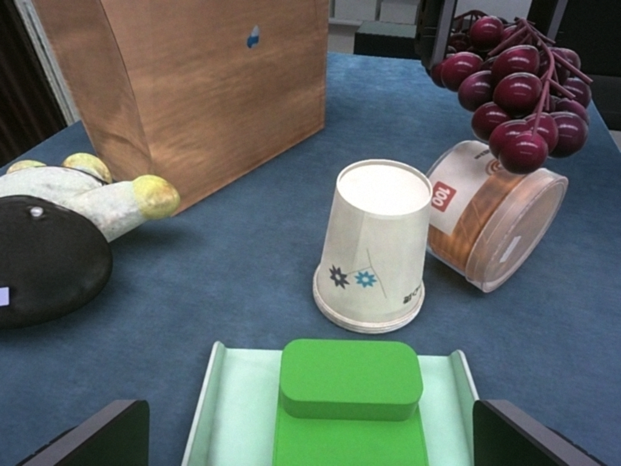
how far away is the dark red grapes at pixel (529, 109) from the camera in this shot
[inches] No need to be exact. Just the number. 6
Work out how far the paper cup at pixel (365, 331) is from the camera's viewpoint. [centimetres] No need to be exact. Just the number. 24
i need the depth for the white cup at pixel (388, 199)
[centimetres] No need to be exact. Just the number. 20
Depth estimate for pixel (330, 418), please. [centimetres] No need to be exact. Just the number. 16
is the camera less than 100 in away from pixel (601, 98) yes
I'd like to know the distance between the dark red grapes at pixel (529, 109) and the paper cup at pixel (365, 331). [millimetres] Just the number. 147
